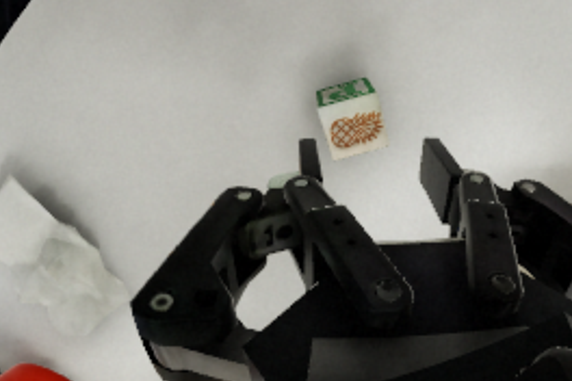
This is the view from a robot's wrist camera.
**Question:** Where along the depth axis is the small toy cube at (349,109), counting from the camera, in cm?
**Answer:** Close to 17.9 cm.

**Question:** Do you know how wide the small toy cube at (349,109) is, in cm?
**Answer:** 2.9 cm, roughly.

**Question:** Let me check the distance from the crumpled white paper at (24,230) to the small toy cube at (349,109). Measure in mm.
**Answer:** The distance is about 246 mm.

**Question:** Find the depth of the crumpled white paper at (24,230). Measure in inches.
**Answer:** It's 9.4 in away.

